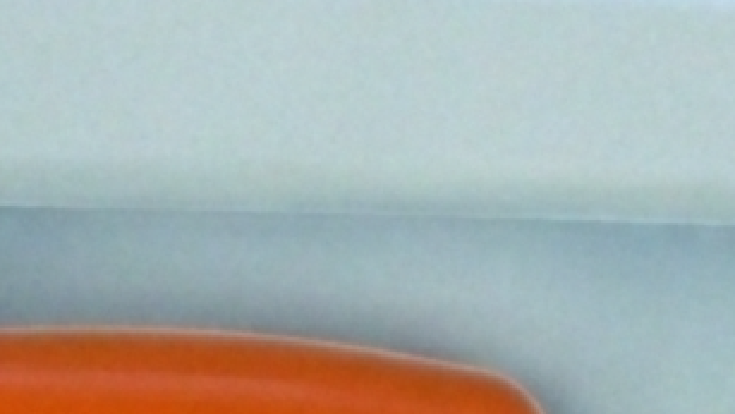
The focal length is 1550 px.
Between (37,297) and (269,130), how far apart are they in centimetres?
7.2

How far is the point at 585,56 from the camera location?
14.2 centimetres

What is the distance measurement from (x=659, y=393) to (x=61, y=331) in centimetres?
8.0

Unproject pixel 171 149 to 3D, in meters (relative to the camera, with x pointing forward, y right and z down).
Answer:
(0.141, -0.018, -0.005)

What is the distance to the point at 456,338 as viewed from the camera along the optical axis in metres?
0.206

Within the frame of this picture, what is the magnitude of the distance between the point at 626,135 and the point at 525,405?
54 mm

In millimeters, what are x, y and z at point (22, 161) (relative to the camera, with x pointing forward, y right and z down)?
(140, -32, -4)

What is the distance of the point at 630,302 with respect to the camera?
20.6cm

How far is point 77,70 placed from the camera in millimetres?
139

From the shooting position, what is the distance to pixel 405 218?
0.665 ft

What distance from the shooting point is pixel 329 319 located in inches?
8.04

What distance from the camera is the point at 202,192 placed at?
14.3 centimetres

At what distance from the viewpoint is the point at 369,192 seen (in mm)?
144

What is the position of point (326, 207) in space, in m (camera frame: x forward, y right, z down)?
(0.145, -0.004, 0.000)

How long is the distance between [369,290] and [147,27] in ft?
0.240

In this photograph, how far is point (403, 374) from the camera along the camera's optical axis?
0.609 ft
